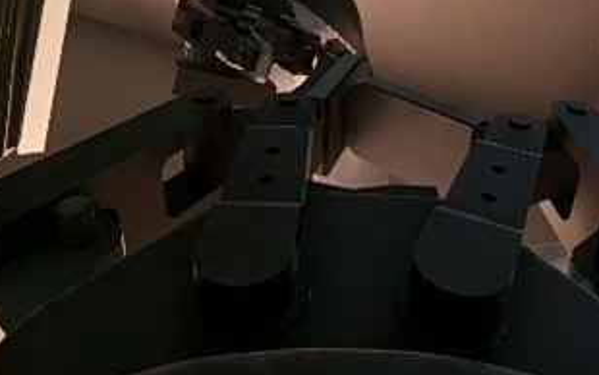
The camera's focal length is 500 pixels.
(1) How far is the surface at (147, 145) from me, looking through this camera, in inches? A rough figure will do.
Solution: 4 in
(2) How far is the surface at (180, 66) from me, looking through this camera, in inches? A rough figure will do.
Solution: 17 in
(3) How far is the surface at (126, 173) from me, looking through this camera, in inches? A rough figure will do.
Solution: 4 in
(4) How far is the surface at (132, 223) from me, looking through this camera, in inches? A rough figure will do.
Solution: 4 in
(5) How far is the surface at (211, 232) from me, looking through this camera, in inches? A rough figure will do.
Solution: 3 in
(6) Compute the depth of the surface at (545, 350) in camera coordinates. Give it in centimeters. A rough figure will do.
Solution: 6 cm
